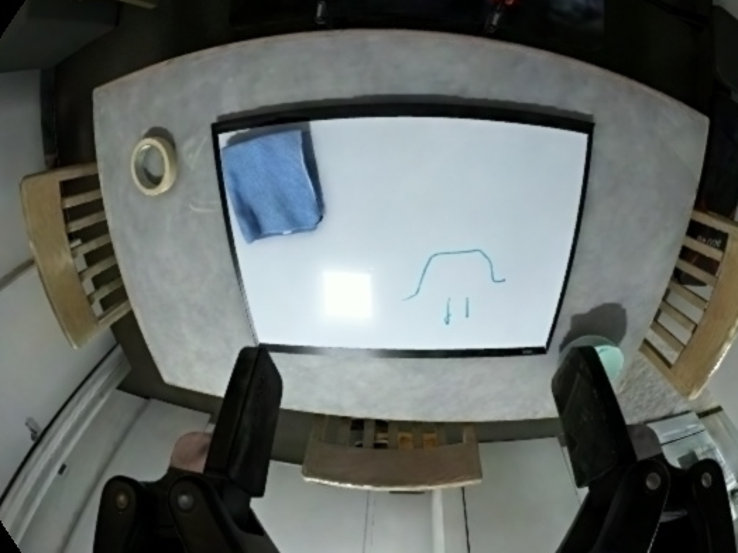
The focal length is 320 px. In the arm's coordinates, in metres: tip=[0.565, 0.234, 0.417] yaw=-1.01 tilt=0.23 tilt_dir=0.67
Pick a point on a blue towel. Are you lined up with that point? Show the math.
Blue towel: at (275, 182)
Going straight down, the gripper lands at: (409, 166)
Error right in the picture ≈ -0.193 m
Error up in the picture ≈ -0.014 m
Picture right, in the arm's axes = (cos(yaw), sin(yaw)) = (cos(-1.01), sin(-1.01)) = (0.532, -0.847)
Picture up, in the arm's axes = (-sin(yaw), cos(yaw)) = (0.847, 0.532)
Move = error right × picture right + error up × picture up = -0.193 × (0.532, -0.847) + (-0.014) × (0.847, 0.532) = (-0.115, 0.156) m
New position = tip + move = (0.565, 0.234) + (-0.115, 0.156) = (0.450, 0.390) m
Length of the move = √((-0.115)² + 0.156²) = 0.194 m
Lined up (within 0.02 m)? 0.194 ≥ 0.02, so no
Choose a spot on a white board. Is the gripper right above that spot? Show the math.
White board: at (398, 236)
Going straight down, the gripper lands at: (409, 166)
Error right in the picture ≈ -0.016 m
Error up in the picture ≈ -0.104 m
Picture right, in the arm's axes = (cos(yaw), sin(yaw)) = (cos(-1.01), sin(-1.01)) = (0.532, -0.847)
Picture up, in the arm's axes = (-sin(yaw), cos(yaw)) = (0.847, 0.532)
Move = error right × picture right + error up × picture up = -0.016 × (0.532, -0.847) + (-0.104) × (0.847, 0.532) = (-0.097, -0.042) m
New position = tip + move = (0.565, 0.234) + (-0.097, -0.042) = (0.468, 0.192) m
Length of the move = √((-0.097)² + (-0.042)²) = 0.106 m
Lined up (within 0.02 m)? 0.106 ≥ 0.02, so no
